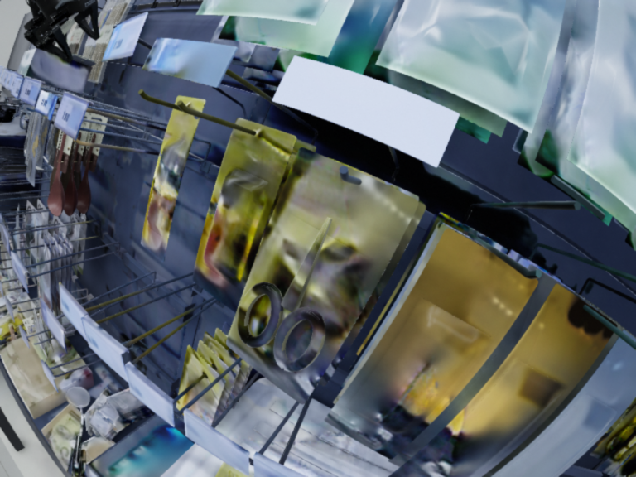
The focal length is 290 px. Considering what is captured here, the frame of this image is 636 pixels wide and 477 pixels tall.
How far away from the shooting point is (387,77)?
211 mm

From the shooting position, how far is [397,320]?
0.872 ft

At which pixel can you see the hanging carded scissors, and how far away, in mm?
(360, 231), 210 mm

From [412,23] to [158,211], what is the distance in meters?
0.346

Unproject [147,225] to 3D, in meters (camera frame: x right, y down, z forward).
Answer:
(-0.237, -0.018, 0.359)

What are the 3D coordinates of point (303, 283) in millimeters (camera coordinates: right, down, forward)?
(-11, 35, 222)

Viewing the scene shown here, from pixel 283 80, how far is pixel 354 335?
22.6 centimetres

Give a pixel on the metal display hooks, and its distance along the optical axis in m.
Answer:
[146,136], 0.586 m

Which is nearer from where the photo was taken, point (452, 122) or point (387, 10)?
point (452, 122)

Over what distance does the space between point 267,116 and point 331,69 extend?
0.429 m

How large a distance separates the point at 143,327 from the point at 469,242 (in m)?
0.900

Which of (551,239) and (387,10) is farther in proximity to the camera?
(551,239)

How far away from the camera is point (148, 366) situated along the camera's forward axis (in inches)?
28.71

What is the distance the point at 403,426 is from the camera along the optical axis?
260 mm

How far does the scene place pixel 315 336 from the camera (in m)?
0.222

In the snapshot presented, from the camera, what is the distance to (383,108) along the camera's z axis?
0.132 metres

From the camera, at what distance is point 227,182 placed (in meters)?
0.308

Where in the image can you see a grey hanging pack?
[31, 174]

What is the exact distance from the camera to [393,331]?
268 millimetres

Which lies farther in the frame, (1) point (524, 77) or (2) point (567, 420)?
(2) point (567, 420)
